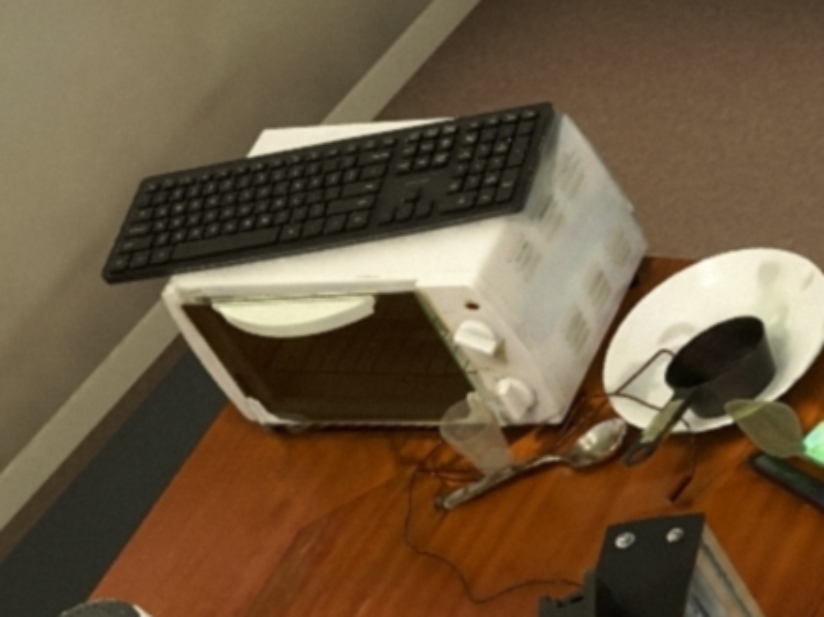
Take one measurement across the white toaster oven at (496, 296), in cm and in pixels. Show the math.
True span ≈ 42.1 cm
Endpoints: (238, 408), (643, 234)
Span in the image = sqrt((643 - 238)^2 + (408 - 234)^2) = 441 px
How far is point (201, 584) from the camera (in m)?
2.666
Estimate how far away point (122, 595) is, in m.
2.701
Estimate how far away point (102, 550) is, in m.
4.024
